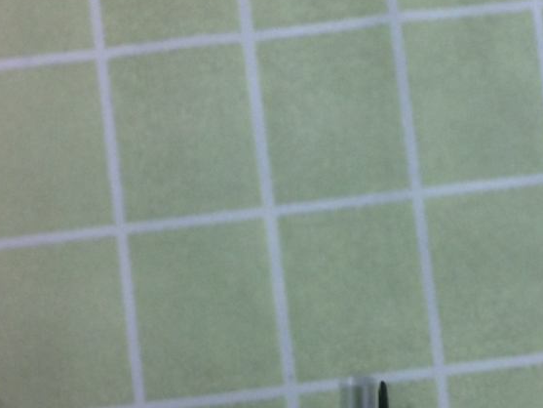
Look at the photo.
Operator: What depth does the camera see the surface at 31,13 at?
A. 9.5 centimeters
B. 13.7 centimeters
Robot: B.
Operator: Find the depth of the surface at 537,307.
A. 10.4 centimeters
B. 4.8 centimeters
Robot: A.
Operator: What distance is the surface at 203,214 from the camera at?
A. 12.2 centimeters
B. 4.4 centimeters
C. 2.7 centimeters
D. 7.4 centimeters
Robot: A.
